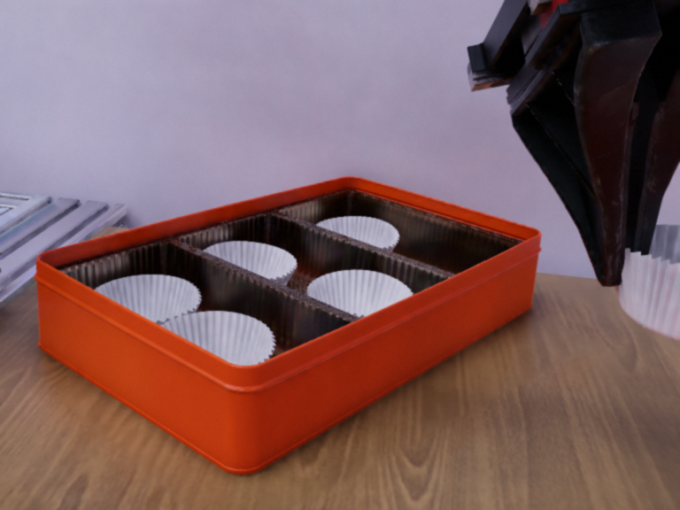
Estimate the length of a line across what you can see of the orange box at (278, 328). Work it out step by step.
Real size: about 32.9 cm
Endpoints: (85, 378), (537, 263)
Apparent size = sqrt((537 - 85)^2 + (378 - 263)^2) = 466 px
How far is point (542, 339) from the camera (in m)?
0.57
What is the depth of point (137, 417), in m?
0.44
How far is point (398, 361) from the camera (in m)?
0.48
